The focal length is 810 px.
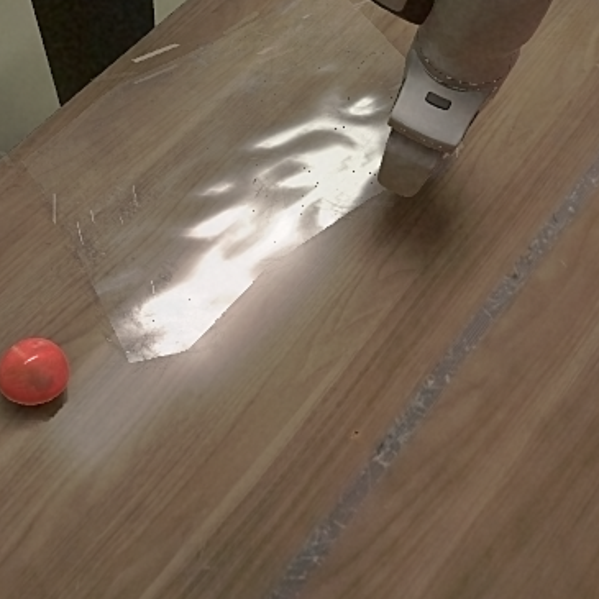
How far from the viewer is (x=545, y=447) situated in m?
0.776

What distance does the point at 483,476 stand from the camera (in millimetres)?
760

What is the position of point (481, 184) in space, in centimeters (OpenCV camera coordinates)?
(19.1, -12.1, 85.7)

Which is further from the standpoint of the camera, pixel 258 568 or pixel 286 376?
pixel 286 376

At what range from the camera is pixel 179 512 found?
716 millimetres

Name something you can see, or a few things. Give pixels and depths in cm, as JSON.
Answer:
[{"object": "clear plastic wrap", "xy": [197, 161], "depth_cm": 82.4}]

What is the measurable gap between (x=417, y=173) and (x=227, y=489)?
1.071ft

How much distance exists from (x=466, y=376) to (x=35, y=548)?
1.367ft

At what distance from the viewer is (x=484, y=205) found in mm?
849

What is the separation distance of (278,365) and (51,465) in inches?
8.71

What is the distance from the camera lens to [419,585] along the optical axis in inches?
28.47

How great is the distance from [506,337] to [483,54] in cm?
29.0

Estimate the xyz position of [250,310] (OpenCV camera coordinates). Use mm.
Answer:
(-48, 10, 782)

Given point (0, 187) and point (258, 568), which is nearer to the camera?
point (258, 568)

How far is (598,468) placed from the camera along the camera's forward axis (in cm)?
77.6

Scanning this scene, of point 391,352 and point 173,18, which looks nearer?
point 391,352

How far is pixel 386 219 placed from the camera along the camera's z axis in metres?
0.831

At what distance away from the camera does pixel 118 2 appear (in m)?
1.210
